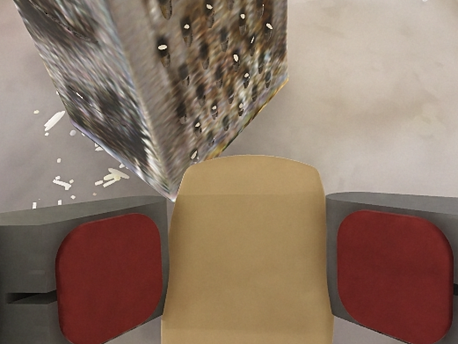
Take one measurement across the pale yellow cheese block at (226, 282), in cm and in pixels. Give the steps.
True size ≈ 4.8 cm
Edge pixels: (168, 282), (326, 282)
Apparent size = 326 - 168 = 158 px
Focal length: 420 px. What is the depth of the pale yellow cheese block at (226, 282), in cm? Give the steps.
Distance = focal length × true size / apparent size = 420 × 4.8 / 158 = 12.8 cm
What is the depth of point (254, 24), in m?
0.157
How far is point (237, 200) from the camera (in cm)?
13.6
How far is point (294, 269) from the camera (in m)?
0.127
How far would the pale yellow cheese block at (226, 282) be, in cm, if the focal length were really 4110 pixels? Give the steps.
Distance = focal length × true size / apparent size = 4110 × 4.8 / 158 = 124.9 cm
